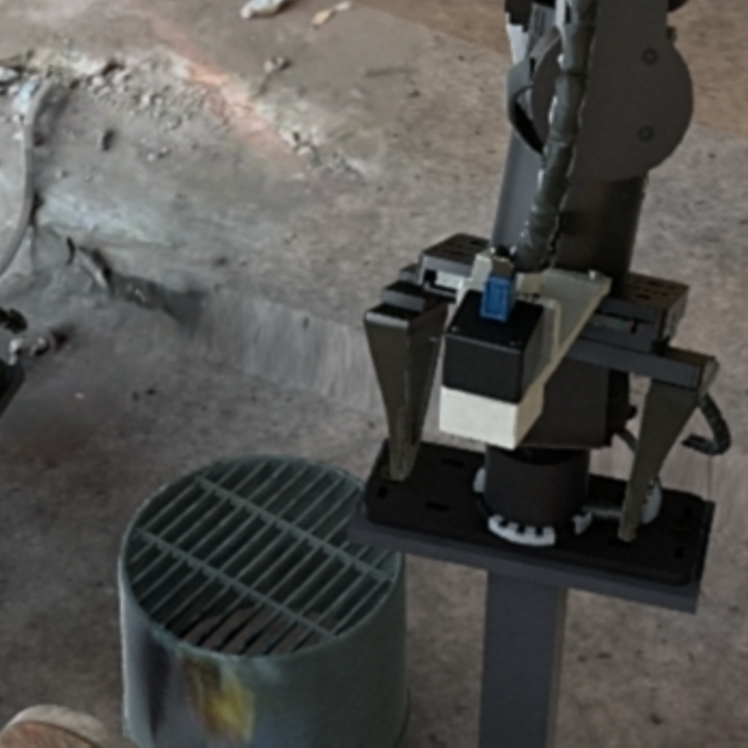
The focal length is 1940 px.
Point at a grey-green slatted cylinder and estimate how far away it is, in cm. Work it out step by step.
Position in the image: (208, 701)
Edges: (120, 601), (406, 601)
Size in pixels = 406 - 120 = 286 px
Physical size ≈ 20.9 cm
Distance from the camera = focal length * physical size / size in pixels = 1940 * 20.9 / 286 = 141.8 cm
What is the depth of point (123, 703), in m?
1.53
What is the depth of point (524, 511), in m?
1.13
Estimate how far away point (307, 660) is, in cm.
136.6
